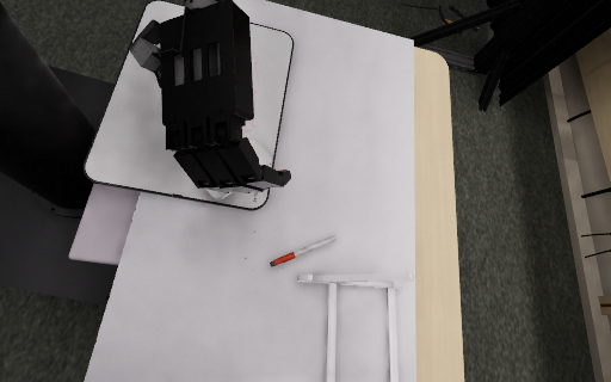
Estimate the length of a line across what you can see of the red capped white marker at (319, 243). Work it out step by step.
Physical size ≈ 7.9 cm
Edges: (294, 254), (335, 237)
Apparent size = √((335 − 294)² + (254 − 237)²) = 44 px
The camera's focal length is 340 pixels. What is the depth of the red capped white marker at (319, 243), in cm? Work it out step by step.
Depth = focal length × physical size / apparent size = 340 × 7.9 / 44 = 61.0 cm
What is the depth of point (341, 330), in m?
0.55
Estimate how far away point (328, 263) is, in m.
0.58
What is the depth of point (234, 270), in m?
0.54
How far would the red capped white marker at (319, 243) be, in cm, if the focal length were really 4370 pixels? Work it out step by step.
Depth = focal length × physical size / apparent size = 4370 × 7.9 / 44 = 784.6 cm
